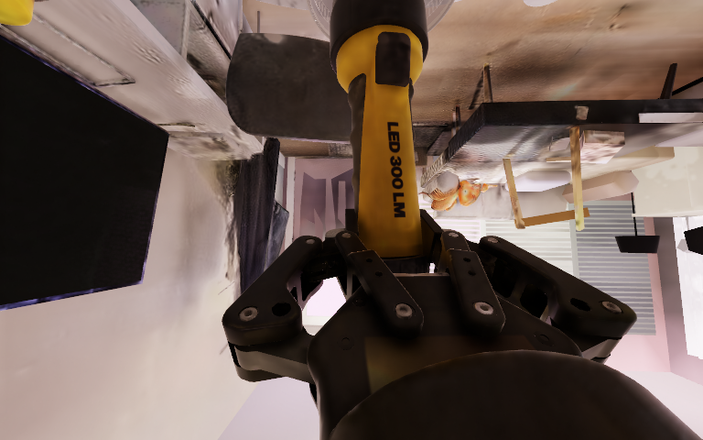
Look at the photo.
Give me the range from the camera to the surface at 74,279. [metres] Leave out the unit.
0.651

Determine whether the surface at 475,308 is positioned farther from the camera than the surface at 579,48.
No.

need distance the surface at 579,48 to the surface at 510,43
[metres] Leave out the unit.
0.399

For the log: distance between the surface at 113,70 and the surface at 74,279 (metres)? Leave out the unit.
0.582

Tell me the distance from the viewpoint to the surface at 397,90. [metres] Leave out the unit.
0.142

Can you estimate how far the surface at 619,115 is from the surface at 475,308 (metres)? Leave out the unit.
1.943

Let me know the depth of the surface at 510,43. [metres] Leave out the unit.
1.268

